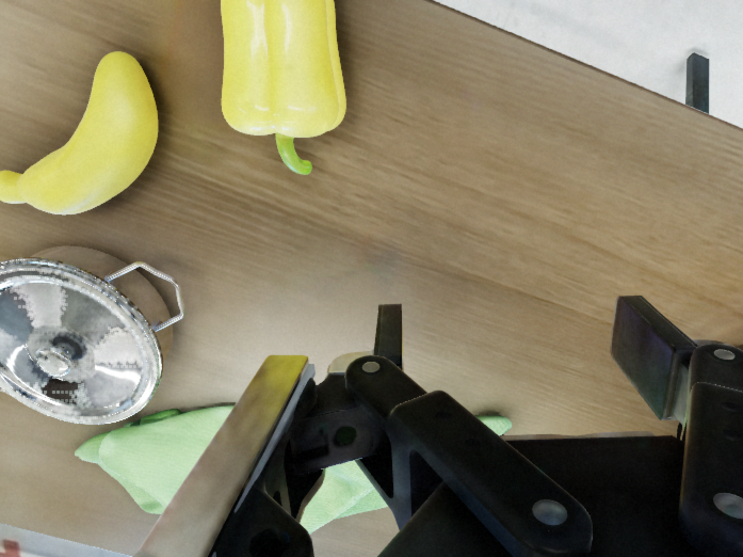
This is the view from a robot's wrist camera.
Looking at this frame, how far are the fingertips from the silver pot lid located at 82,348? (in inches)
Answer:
9in.
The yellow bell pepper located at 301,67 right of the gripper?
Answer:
No.
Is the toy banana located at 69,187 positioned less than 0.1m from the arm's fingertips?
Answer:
No.
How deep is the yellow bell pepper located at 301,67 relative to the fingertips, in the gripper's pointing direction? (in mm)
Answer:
47mm.
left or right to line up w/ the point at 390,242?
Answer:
Left.
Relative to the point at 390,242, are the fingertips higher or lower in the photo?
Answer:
Lower.
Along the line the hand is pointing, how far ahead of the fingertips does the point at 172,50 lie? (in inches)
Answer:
4in.
